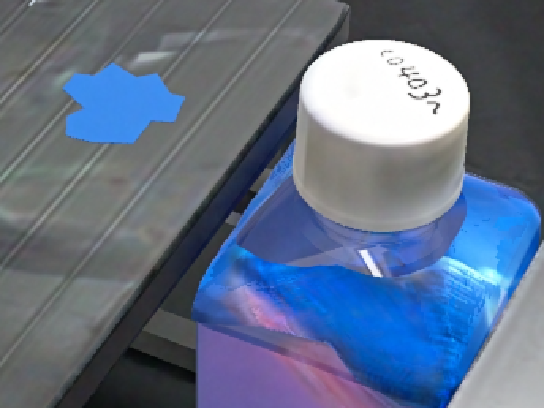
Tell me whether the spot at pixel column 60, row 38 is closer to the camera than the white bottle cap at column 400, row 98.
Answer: No
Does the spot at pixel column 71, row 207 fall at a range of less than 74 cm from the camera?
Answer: Yes
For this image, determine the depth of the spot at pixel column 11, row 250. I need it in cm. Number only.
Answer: 40.4
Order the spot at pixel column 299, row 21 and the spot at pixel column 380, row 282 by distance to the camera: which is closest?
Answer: spot at pixel column 380, row 282
